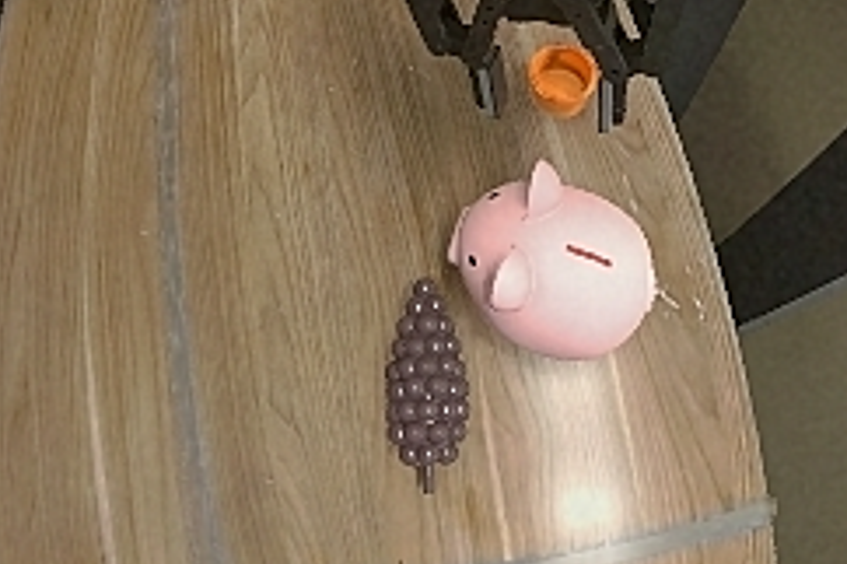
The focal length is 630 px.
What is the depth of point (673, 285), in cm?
47.8
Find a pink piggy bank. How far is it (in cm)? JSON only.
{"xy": [554, 260], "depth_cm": 38.0}
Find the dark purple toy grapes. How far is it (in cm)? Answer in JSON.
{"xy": [421, 355], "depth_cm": 43.8}
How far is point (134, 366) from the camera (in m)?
0.52
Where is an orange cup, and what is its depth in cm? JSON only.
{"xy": [561, 89], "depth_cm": 53.1}
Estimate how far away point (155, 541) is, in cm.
47.8
